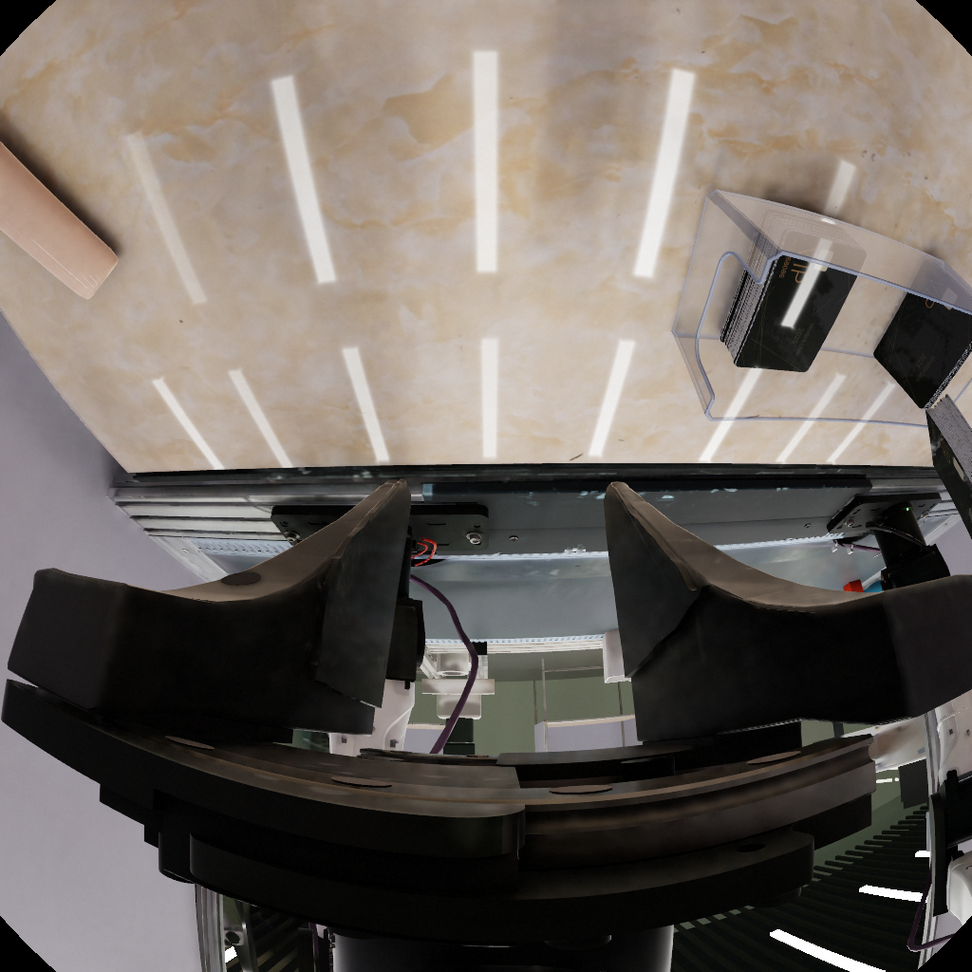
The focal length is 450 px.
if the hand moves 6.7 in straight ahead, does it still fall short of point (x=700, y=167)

nope

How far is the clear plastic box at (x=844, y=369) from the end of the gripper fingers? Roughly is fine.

The fingertips are 10 in from the clear plastic box at (x=844, y=369).

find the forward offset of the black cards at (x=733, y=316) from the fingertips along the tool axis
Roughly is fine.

Approx. 4 in.

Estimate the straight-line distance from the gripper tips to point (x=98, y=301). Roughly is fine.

Point (x=98, y=301) is 11 in away.

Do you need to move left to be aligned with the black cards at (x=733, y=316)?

nope

